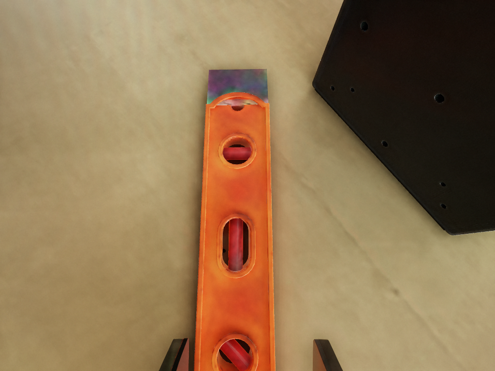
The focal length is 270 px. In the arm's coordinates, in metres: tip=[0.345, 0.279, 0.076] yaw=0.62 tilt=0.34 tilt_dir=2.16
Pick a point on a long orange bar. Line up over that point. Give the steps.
Long orange bar: pixel (226, 317)
Going straight down, the gripper lands at: (251, 347)
Gap right in the image ≈ -0.012 m
Gap up in the image ≈ 0.014 m
Image right, in the arm's axes = (cos(yaw), sin(yaw)) = (cos(0.62), sin(0.62)) = (0.814, 0.581)
Image up, in the arm's axes = (-sin(yaw), cos(yaw)) = (-0.581, 0.814)
Move = gap right × image right + gap up × image up = -0.012 × (0.814, 0.581) + 0.014 × (-0.581, 0.814) = (-0.018, 0.004) m
Target = tip + move = (0.345, 0.279) + (-0.018, 0.004) = (0.327, 0.283) m
Length of the move = √((-0.018)² + 0.004²) = 0.018 m
Lined up to begin with (within 0.02 m)? 0.018 < 0.02, so yes
